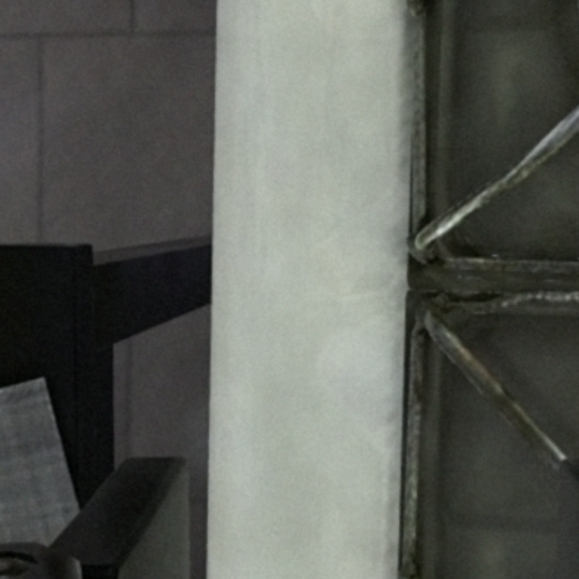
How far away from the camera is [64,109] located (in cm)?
136.1

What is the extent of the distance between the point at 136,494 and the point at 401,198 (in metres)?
0.303

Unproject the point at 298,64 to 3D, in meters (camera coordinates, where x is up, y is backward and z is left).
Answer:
(0.086, -0.394, -0.003)

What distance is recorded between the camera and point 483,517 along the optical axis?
0.421m

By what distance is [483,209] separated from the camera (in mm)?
410

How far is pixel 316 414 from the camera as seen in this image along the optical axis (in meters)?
0.409

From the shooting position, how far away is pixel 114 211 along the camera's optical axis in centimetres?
136.2

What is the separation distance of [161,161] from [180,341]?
9.18 inches

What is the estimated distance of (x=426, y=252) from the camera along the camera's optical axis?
14.97 inches

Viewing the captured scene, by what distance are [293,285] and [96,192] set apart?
100.2 cm

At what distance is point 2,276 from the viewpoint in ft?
1.976

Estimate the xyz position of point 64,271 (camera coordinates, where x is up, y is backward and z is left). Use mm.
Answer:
(10, -596, 127)

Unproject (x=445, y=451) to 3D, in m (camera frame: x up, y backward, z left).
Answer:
(-0.065, -0.421, -0.063)

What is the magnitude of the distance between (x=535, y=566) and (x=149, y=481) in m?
0.343

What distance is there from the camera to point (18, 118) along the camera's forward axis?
54.05 inches

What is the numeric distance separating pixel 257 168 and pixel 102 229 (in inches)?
39.32

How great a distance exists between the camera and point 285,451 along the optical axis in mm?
408
